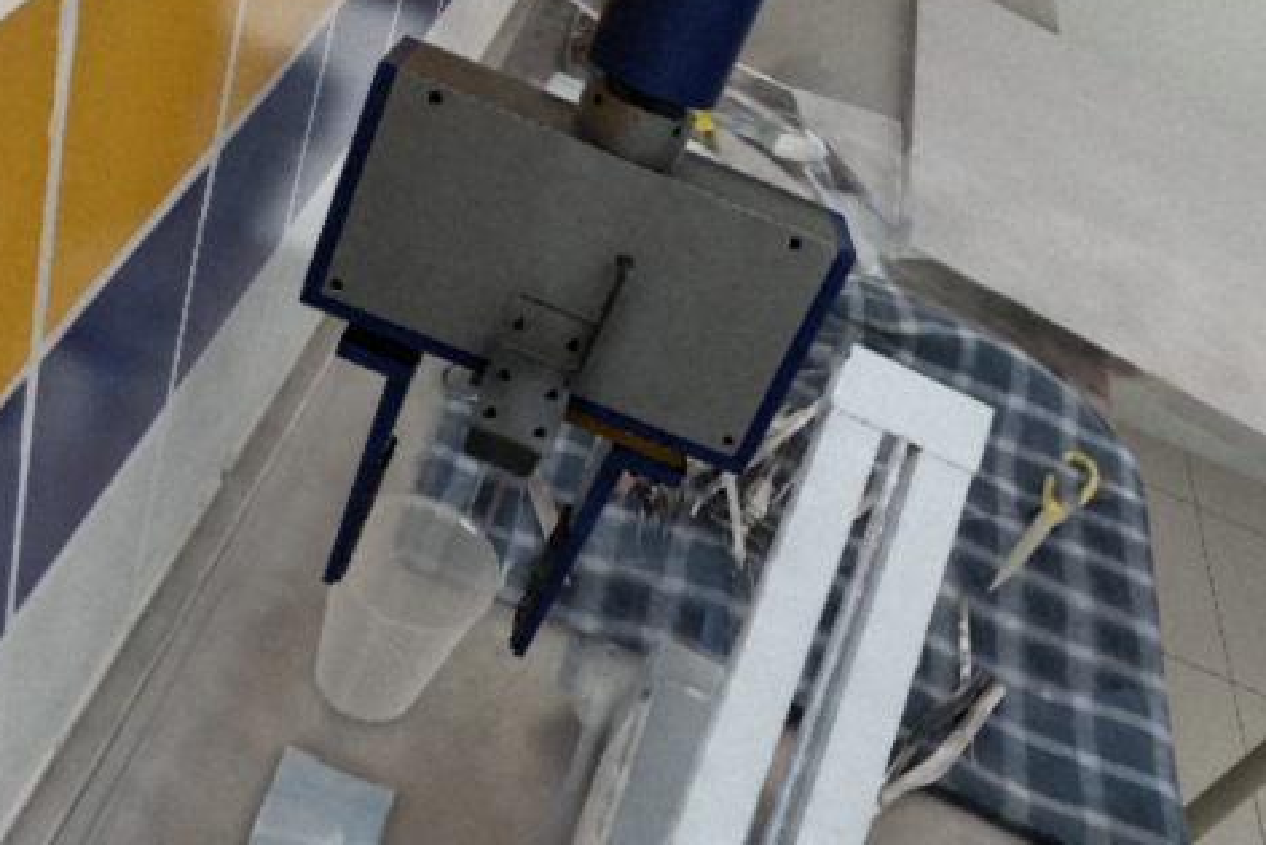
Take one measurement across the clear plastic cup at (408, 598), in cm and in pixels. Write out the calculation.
Physical span ≈ 10.1 cm
Edges: (349, 715), (455, 508)
Span in pixels = √((455 - 349)² + (715 - 508)²) = 233 px
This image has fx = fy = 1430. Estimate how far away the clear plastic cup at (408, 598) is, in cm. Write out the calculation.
Distance = focal length × physical span / span in pixels = 1430 × 10.1 / 233 = 62.0 cm
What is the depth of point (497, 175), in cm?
42.9
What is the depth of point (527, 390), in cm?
43.9
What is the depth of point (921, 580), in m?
0.473
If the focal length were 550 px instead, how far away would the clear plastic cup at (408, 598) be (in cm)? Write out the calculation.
Distance = focal length × physical span / span in pixels = 550 × 10.1 / 233 = 23.8 cm
